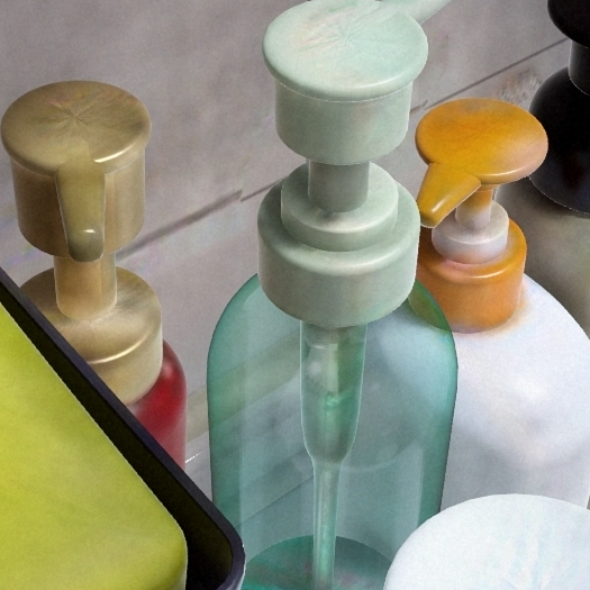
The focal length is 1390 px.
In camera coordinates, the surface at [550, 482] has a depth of 38 centimetres.
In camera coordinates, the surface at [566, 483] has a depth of 38 centimetres.
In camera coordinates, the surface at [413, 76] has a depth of 26 centimetres.
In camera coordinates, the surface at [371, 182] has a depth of 30 centimetres.
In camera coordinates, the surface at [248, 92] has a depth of 43 centimetres.
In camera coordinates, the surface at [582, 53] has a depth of 38 centimetres.
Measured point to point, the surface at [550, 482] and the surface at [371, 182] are 12 centimetres apart.
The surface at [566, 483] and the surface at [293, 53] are 17 centimetres apart.
